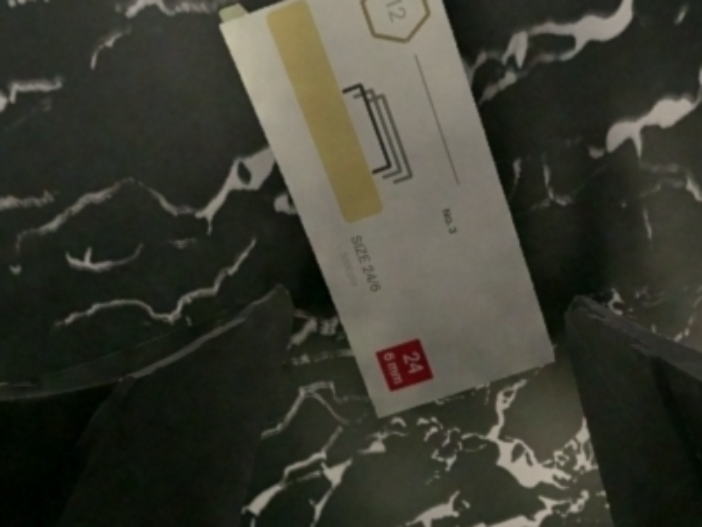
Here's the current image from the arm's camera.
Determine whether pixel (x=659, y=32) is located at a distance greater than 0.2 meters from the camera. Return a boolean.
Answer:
False
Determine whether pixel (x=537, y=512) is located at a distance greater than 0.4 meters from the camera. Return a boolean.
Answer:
False
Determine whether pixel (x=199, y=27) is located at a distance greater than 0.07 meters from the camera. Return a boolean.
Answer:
True
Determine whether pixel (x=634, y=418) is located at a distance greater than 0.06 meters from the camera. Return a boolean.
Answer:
True
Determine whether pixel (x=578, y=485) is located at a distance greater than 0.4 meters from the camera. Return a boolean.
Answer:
False
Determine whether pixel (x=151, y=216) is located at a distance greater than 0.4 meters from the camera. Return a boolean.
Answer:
False
